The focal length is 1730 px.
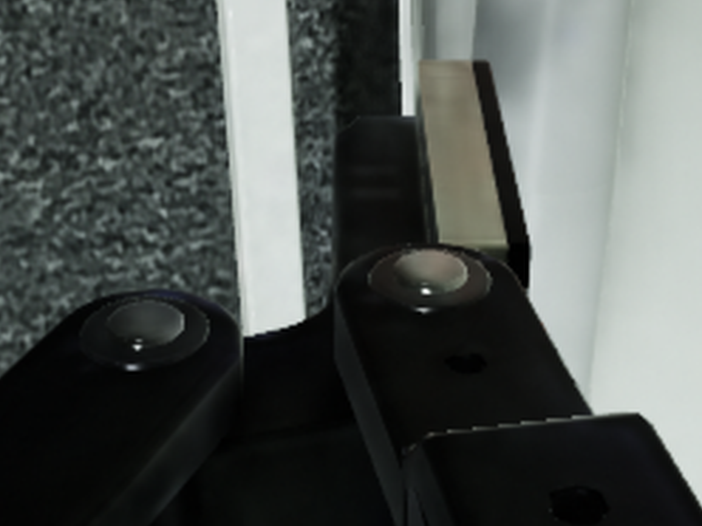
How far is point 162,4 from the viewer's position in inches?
34.33

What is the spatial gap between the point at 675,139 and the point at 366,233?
7.9 cm

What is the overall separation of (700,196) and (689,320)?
17 mm

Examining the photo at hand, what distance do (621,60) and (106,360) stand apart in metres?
0.09

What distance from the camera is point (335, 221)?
5.21 inches

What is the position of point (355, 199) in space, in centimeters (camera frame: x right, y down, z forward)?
(0.0, -0.5, 13.5)

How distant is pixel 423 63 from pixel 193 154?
30.45 inches

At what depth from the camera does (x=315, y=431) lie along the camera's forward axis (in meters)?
0.11

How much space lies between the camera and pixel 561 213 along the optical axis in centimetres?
17.9

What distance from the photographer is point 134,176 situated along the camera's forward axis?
2.991 feet

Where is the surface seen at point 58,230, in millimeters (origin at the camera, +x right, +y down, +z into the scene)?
(-155, -17, 913)

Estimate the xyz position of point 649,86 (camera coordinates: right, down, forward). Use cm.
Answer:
(3.4, -2.0, 19.5)

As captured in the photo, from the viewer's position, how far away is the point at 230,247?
0.95 m

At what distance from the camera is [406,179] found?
0.14 meters

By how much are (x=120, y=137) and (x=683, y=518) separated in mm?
830

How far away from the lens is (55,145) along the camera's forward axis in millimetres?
890

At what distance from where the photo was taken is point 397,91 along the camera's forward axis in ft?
3.07
